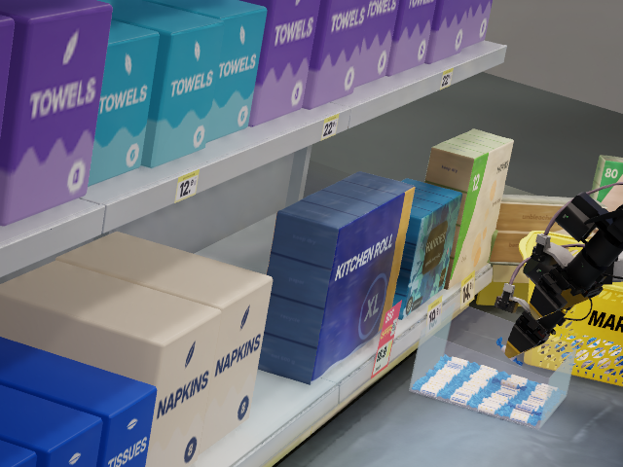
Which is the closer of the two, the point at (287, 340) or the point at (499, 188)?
point at (287, 340)
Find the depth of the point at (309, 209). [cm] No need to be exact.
329
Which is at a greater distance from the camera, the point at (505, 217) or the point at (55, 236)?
point at (505, 217)
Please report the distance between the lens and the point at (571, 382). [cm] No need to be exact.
389
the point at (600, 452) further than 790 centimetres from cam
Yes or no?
no
